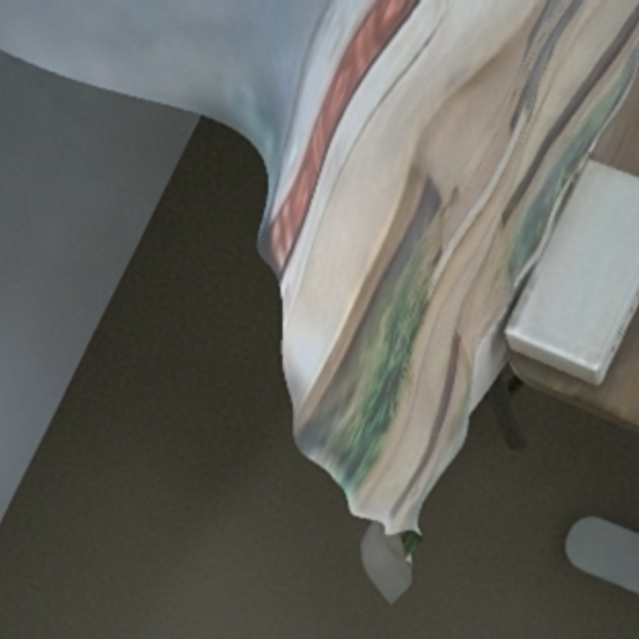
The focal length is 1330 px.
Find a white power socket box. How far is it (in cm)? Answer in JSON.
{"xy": [615, 254], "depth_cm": 91.3}
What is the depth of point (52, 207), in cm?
175.3
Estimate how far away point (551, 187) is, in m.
0.870
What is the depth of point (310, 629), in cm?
181.1
